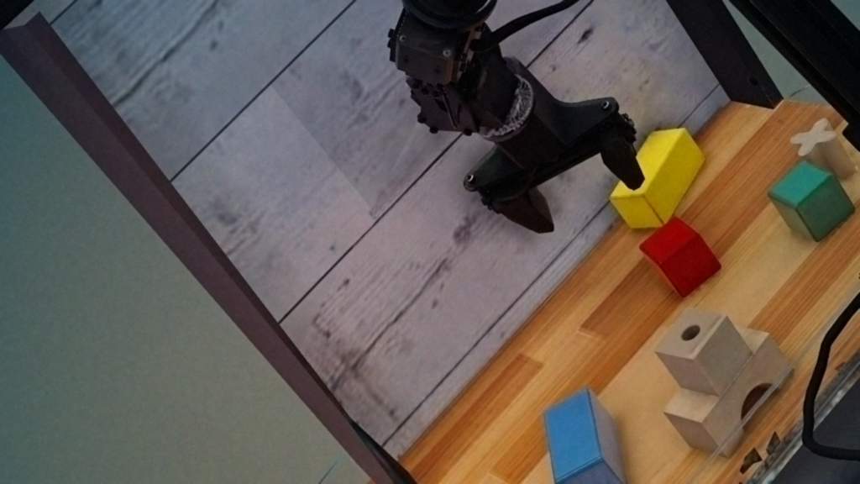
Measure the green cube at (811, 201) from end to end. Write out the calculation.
Real size ≈ 4.0 cm
Opposite edges: (787, 174), (835, 227)
Apparent size = √((835 − 787)² + (227 − 174)²) = 72 px
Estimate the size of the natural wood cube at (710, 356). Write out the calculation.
Real size ≈ 4.0 cm
Opposite edges: (672, 326), (735, 376)
Apparent size = √((735 − 672)² + (376 − 326)²) = 80 px
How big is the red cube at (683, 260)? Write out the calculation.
Real size ≈ 4.0 cm
Opposite edges: (658, 229), (702, 283)
Apparent size = √((702 − 658)² + (283 − 229)²) = 70 px
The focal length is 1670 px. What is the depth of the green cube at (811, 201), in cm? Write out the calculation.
Distance from the camera = focal length × real size / apparent size = 1670 × 4.0 / 72 = 92.8 cm
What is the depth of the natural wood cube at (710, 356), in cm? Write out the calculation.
Distance from the camera = focal length × real size / apparent size = 1670 × 4.0 / 80 = 83.5 cm
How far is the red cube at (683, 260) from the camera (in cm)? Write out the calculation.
Distance from the camera = focal length × real size / apparent size = 1670 × 4.0 / 70 = 95.4 cm
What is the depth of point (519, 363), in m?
1.001
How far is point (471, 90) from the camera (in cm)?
88.6
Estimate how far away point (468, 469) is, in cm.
95.3
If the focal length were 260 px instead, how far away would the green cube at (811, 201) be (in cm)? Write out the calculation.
Distance from the camera = focal length × real size / apparent size = 260 × 4.0 / 72 = 14.4 cm
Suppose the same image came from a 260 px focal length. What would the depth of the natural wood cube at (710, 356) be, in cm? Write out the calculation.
Distance from the camera = focal length × real size / apparent size = 260 × 4.0 / 80 = 13.0 cm
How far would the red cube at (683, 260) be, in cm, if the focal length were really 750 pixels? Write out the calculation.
Distance from the camera = focal length × real size / apparent size = 750 × 4.0 / 70 = 42.9 cm
